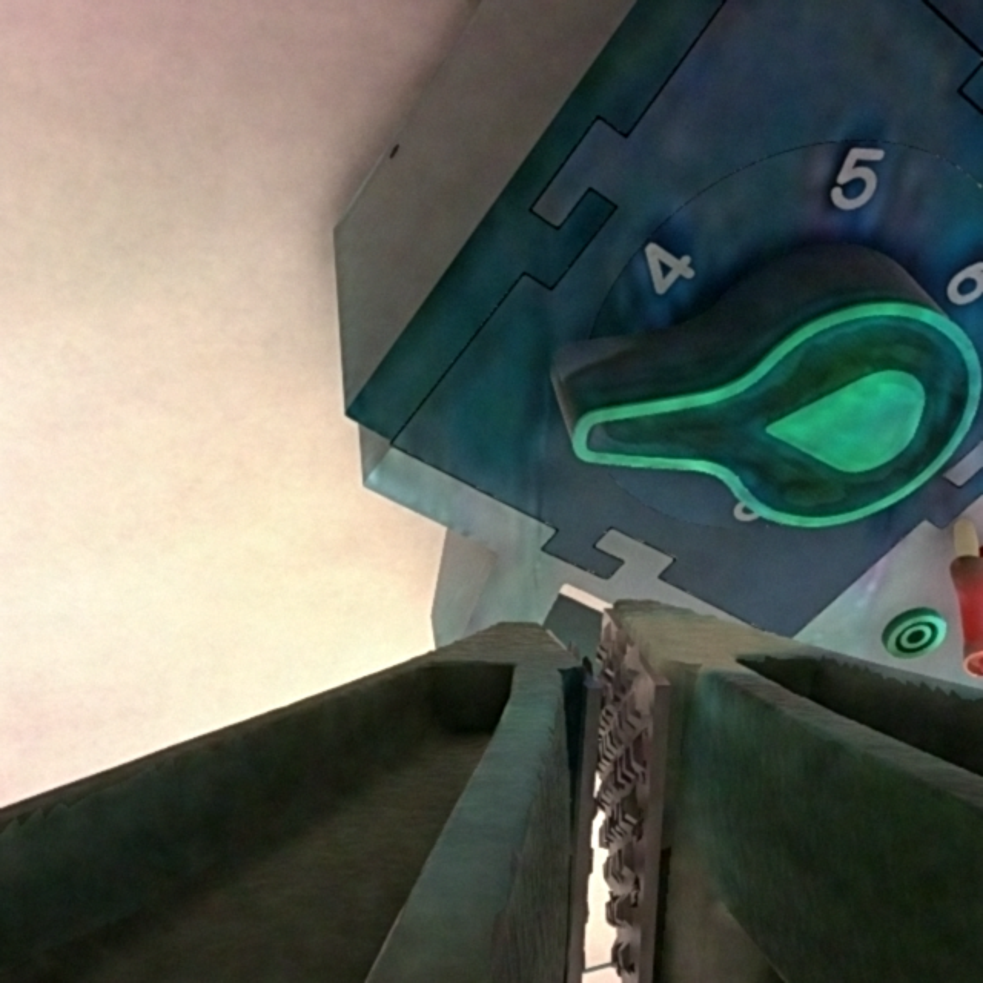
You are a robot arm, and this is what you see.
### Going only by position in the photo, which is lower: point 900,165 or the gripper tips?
The gripper tips are lower in the photo.

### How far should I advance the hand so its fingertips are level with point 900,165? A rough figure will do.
4 inches.

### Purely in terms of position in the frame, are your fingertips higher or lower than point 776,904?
In the frame, the fingertips appear higher than point 776,904.

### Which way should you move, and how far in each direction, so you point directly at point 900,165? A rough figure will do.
2 inches to the right, 1 inch up.

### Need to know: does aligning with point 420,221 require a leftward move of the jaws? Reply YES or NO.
YES.

